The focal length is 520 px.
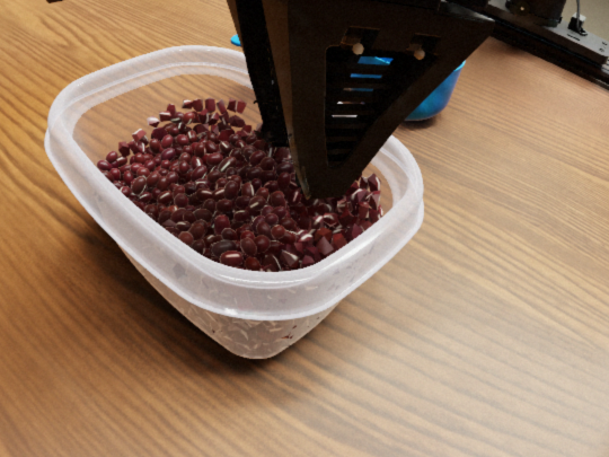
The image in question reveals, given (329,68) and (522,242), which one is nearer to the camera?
(329,68)

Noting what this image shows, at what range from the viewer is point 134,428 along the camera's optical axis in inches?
7.40

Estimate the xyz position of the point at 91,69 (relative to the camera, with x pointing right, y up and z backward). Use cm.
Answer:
(-17.0, 12.2, -37.6)

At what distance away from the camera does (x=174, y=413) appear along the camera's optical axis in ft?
0.641

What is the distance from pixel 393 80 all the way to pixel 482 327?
5.59 inches

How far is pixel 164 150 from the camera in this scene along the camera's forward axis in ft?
0.839

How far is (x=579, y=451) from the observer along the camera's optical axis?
196mm

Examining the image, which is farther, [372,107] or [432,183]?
[432,183]

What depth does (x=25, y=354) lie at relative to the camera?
0.201 m

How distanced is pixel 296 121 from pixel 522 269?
187 mm

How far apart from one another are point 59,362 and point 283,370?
0.316ft

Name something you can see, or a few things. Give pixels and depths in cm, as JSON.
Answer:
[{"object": "clear plastic container", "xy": [167, 264], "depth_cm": 16.1}]

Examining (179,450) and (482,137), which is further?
(482,137)

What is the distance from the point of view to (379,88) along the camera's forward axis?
0.158 m

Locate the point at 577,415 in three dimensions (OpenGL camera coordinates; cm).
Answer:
(12.5, -9.0, -21.0)

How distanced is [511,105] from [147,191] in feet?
1.072

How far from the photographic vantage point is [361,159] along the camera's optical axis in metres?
0.172

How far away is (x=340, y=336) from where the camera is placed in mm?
233
